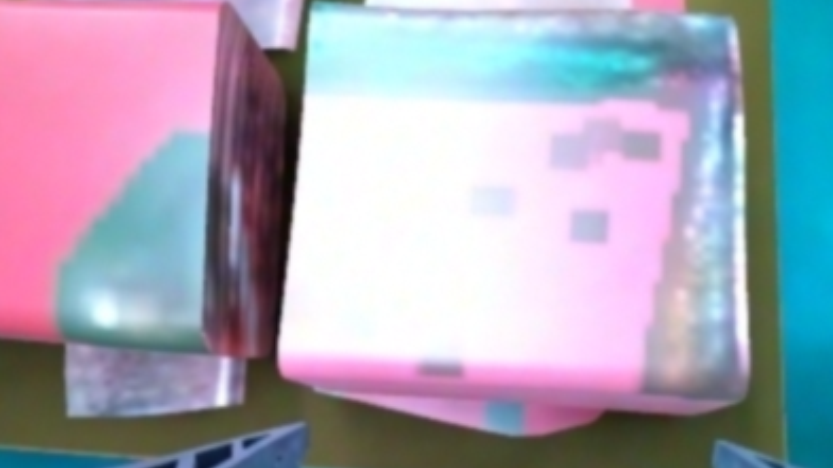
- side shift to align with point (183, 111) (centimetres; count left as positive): +9.6
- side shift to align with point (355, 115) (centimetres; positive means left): +4.6
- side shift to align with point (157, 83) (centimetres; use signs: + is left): +10.4
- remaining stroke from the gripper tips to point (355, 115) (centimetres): 9.3
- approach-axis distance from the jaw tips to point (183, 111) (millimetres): 93
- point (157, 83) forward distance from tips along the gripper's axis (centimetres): 9.6
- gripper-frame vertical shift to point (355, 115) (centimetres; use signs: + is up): +5.4
